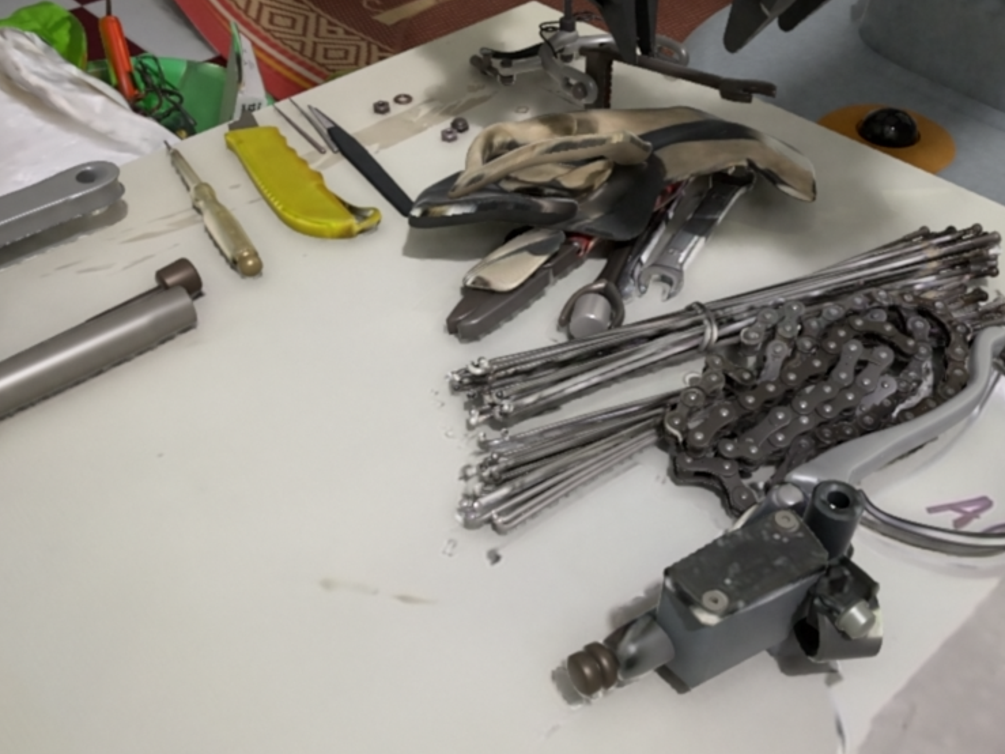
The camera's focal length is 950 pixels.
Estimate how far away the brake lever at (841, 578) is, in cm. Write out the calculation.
Physical size ~ 6.5 cm
Endpoints: (773, 485), (883, 635)
Size in pixels = sqrt((883 - 773)**2 + (635 - 485)**2) = 186 px
Depth = focal length * physical size / size in pixels = 950 * 6.5 / 186 = 33.2 cm
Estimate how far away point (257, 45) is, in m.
1.401
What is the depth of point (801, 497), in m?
0.347
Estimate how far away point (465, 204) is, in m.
0.464
